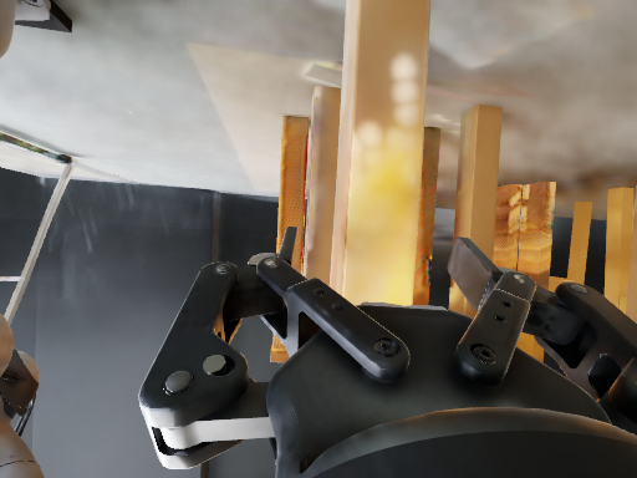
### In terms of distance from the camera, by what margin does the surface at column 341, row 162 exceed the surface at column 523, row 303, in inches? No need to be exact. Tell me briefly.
Close to 4 inches.

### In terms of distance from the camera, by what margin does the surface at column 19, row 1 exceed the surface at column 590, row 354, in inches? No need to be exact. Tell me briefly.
Close to 6 inches.

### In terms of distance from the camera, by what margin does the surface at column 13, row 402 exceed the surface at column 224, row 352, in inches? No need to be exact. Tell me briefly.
Close to 15 inches.

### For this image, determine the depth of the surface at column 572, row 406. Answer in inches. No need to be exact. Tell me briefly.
Roughly 3 inches from the viewpoint.

